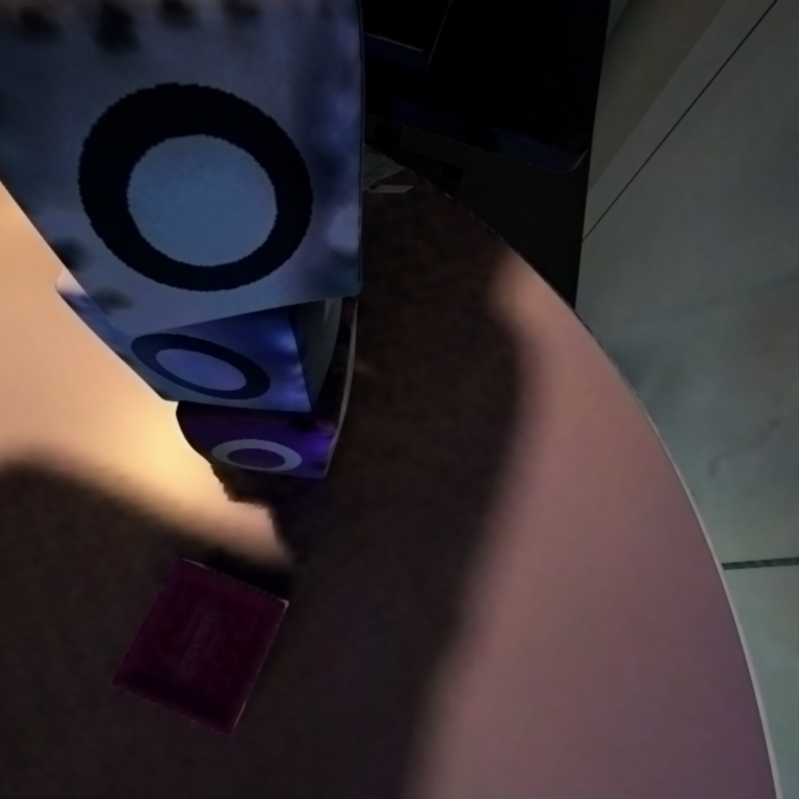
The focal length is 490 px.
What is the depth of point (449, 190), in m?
1.766
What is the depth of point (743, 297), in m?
0.911
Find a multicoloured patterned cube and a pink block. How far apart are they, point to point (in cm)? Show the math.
Multicoloured patterned cube: at (212, 435), depth ≈ 23.6 cm
Pink block: at (171, 668), depth ≈ 20.6 cm
Offset in the image plane ≈ 9.6 cm
Depth offset = 23.6 - 20.6 = 3.0 cm
Distance = √(offset in the image plane² + depth offset²) = √(9.6² + 3.0²) = 10.1 cm
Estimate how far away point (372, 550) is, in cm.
28.4
